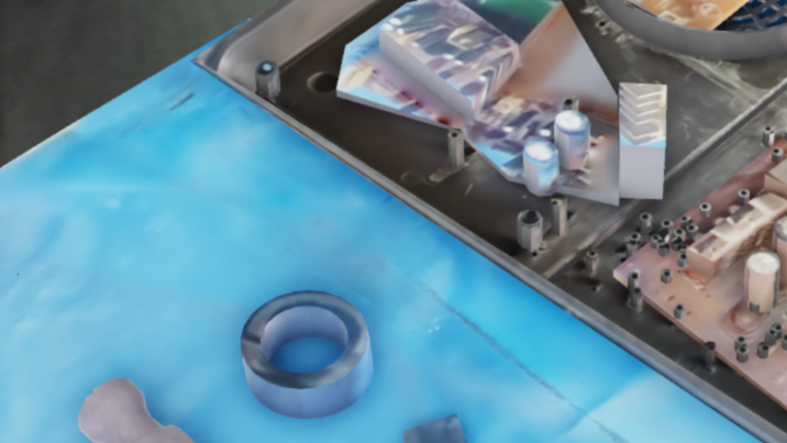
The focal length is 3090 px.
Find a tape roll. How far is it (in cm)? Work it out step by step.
Pixel: (351, 385)
Endpoints: (296, 291), (317, 417)
Size in the image = √((317 − 296)² + (417 − 291)²) = 128 px
Actual size ≈ 5.3 cm
Depth = focal length × actual size / size in the image = 3090 × 5.3 / 128 = 127.9 cm
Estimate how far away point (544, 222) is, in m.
1.26
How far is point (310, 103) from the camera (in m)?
1.31
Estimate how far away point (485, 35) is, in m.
1.31
